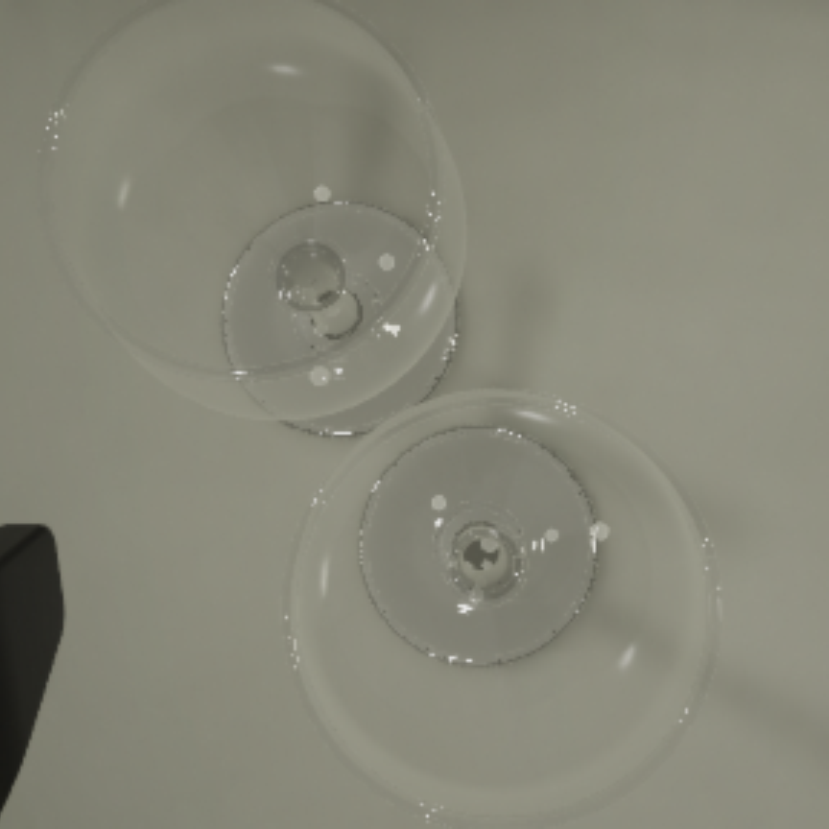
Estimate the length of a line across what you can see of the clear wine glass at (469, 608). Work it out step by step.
Actual span ≈ 5.3 cm
Edge pixels: (279, 608), (722, 608)
Span in the image = 722 − 279 = 443 px
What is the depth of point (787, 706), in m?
0.289
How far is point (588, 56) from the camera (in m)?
0.297
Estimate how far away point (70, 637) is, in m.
0.291
